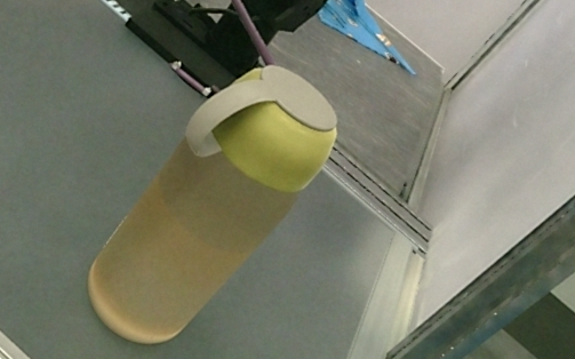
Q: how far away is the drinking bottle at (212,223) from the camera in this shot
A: 0.333 m
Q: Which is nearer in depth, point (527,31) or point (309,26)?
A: point (309,26)
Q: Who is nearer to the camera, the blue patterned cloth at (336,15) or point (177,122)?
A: point (177,122)
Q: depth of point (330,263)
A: 0.592 m
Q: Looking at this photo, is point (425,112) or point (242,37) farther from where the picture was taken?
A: point (425,112)
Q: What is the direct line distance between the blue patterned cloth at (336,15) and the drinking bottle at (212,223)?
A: 0.916 m
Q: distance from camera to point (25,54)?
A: 0.525 m
